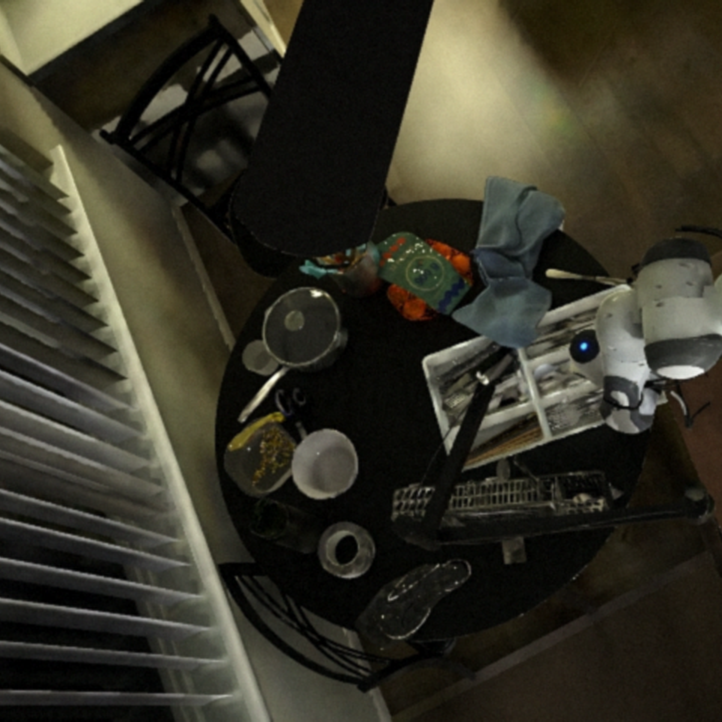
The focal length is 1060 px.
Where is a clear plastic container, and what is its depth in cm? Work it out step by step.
Location: (250, 467)
Opposite edges: (236, 483), (287, 432)
Span in the image = √((287 - 236)² + (483 - 432)²) = 72 px
Real span ≈ 16.9 cm
Depth = focal length × real span / span in the image = 1060 × 16.9 / 72 = 248.8 cm
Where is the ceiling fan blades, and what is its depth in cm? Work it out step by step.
Location: (369, 68)
Opposite edges: (267, 102), (397, 136)
Span in the image = √((397 - 267)² + (136 - 102)²) = 134 px
Real span ≈ 14.4 cm
Depth = focal length × real span / span in the image = 1060 × 14.4 / 134 = 113.9 cm
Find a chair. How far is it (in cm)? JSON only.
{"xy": [254, 253], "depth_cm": 309.3}
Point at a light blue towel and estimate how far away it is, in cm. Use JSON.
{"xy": [537, 212], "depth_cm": 250.8}
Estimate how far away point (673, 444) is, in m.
3.003
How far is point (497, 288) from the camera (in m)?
2.440
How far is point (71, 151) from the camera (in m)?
3.085
